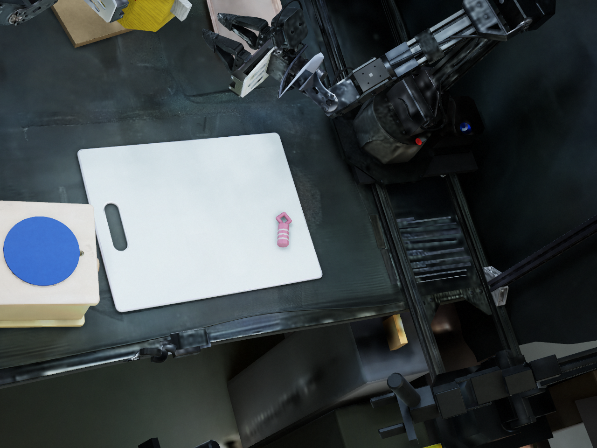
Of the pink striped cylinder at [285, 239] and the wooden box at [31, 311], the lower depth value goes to the wooden box.
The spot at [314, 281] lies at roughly one hundred fifty-three centimetres from the camera.
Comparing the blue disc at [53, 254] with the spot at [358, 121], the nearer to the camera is the blue disc at [53, 254].
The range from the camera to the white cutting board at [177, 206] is one hundred forty-eight centimetres.
